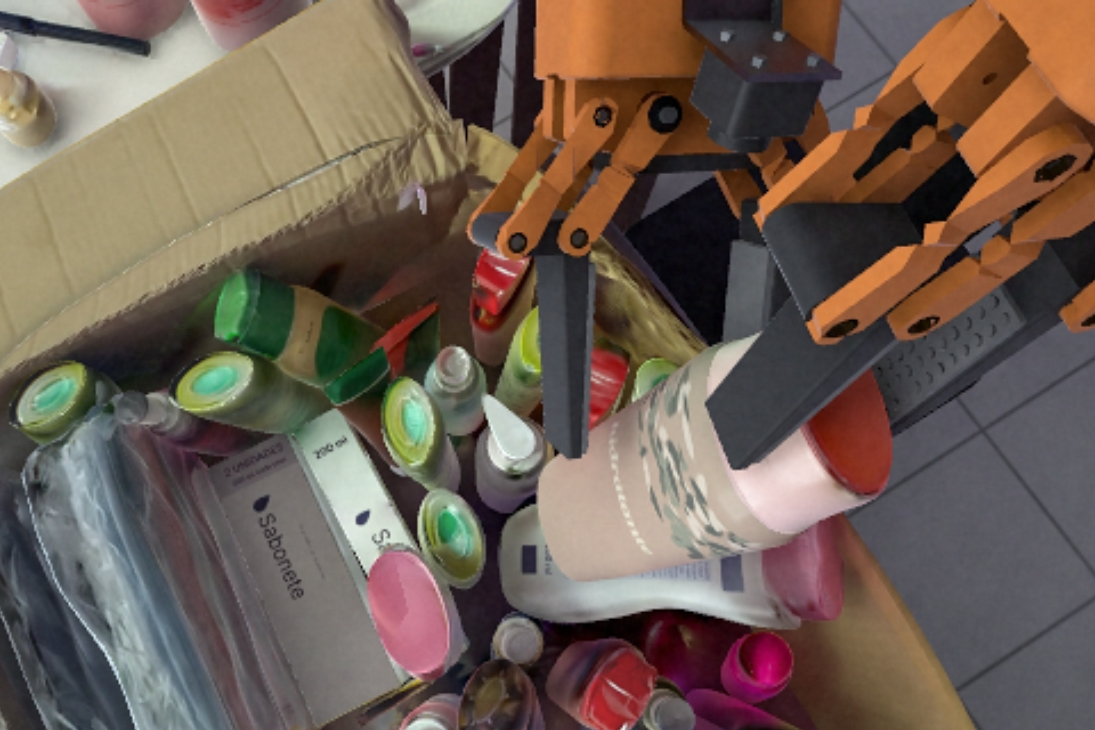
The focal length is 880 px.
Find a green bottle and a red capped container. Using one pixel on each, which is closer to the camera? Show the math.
Green bottle: at (211, 379), depth ≈ 48.3 cm
Red capped container: at (601, 687), depth ≈ 42.7 cm
Compare the depths: 42.7 < 48.3
Answer: red capped container
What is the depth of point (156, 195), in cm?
50.9
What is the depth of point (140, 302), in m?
0.486
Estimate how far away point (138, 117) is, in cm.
52.6
